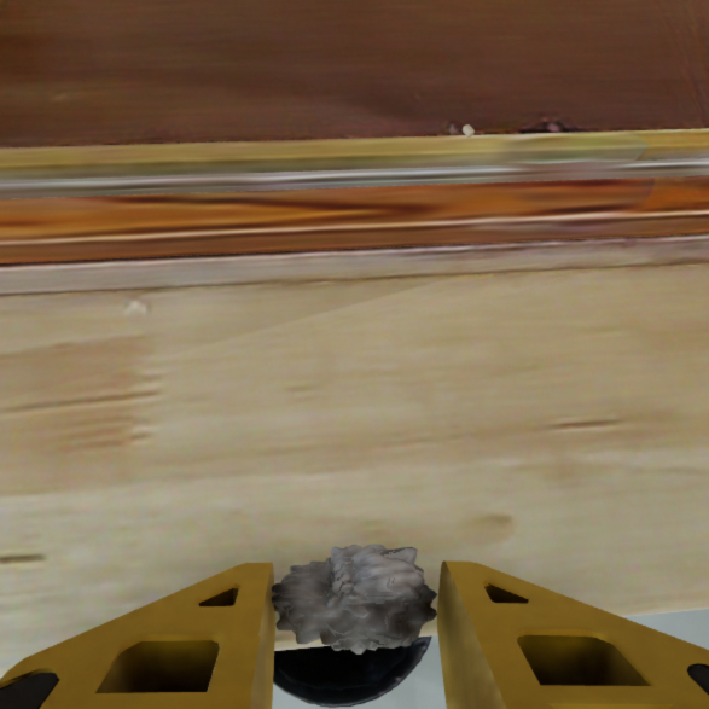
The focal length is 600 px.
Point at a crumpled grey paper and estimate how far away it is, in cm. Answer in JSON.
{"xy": [364, 616], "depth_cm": 8.0}
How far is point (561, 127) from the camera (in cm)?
15.9
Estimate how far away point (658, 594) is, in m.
0.125
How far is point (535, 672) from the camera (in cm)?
7.0
